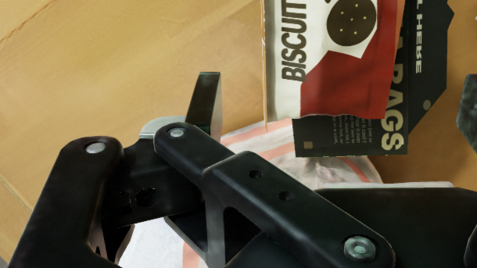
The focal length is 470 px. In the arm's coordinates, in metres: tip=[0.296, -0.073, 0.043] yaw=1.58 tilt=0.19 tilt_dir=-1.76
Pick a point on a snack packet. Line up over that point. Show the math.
Snack packet: at (336, 50)
Going straight down, the gripper lands at: (341, 43)
Error right in the image ≈ -0.002 m
Error up in the image ≈ -0.003 m
Image right, in the arm's axes = (cos(yaw), sin(yaw)) = (cos(1.58), sin(1.58)) = (-0.009, 1.000)
Image up, in the arm's axes = (-sin(yaw), cos(yaw)) = (-1.000, -0.009)
Move = error right × image right + error up × image up = -0.002 × (-0.009, 1.000) + (-0.003) × (-1.000, -0.009) = (0.003, -0.002) m
Goal = tip + move = (0.296, -0.073) + (0.003, -0.002) = (0.299, -0.075) m
Length of the move = √(0.003² + (-0.002)²) = 0.004 m
Lined up to begin with (within 0.02 m)? 0.004 < 0.02, so yes
